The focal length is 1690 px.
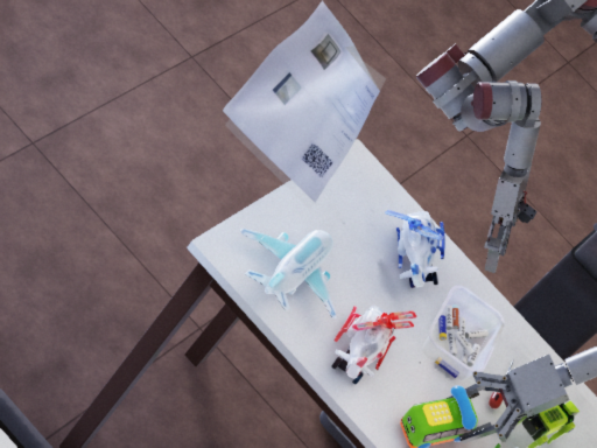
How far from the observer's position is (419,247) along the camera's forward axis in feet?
10.452

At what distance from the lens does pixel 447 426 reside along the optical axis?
2.972 meters

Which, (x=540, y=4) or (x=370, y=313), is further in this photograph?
(x=540, y=4)

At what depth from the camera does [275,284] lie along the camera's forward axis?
2981 millimetres

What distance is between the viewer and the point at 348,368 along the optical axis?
295.6 cm

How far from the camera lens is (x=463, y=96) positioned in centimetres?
317.1

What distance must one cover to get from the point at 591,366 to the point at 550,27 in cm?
67.9

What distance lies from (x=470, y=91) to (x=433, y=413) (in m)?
0.622

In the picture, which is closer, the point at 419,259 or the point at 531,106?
the point at 531,106

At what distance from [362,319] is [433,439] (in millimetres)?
249

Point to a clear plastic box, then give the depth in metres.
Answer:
[486,315], 3.235 metres

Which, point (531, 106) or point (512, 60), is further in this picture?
point (512, 60)

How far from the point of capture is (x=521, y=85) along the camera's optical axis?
9.675 feet

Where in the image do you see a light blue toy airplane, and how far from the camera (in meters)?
[294,270], 3.018 meters

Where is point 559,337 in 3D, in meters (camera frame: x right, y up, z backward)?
(0.550, -0.240, -3.572)

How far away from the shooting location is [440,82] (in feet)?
10.395

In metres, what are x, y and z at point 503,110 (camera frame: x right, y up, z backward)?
(0.354, 0.197, -2.935)

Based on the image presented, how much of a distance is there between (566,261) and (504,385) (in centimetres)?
54.0

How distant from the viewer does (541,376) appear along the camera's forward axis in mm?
3000
